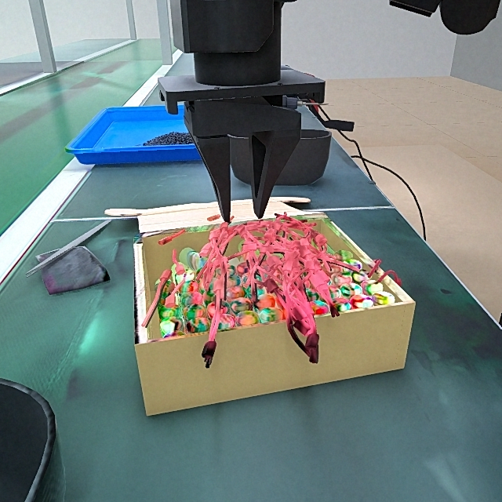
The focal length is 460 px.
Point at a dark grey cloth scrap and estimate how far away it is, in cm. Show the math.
Pixel: (65, 272)
Endpoints: (43, 279), (99, 261)
Apparent span = √((99 − 43)² + (279 − 261)²) = 59 px
Physical span ≈ 5.0 cm
Distance = focal length × physical span ÷ apparent span = 460 × 5.0 ÷ 59 = 39.0 cm
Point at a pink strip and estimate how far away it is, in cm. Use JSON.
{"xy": [321, 285], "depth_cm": 26.7}
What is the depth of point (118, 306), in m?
0.373
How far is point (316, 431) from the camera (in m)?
0.260
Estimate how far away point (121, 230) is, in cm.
50.1
